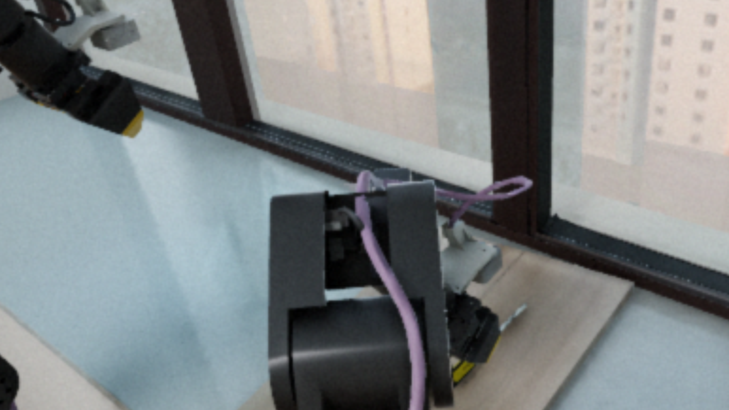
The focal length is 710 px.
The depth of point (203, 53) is one hundred fifty centimetres.
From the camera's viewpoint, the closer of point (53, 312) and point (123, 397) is point (123, 397).
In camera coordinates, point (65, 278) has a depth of one hundred eighteen centimetres.
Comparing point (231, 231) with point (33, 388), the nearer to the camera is point (231, 231).
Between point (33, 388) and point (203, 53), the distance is seventy-six centimetres.
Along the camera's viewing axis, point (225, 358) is ninety-five centimetres out.
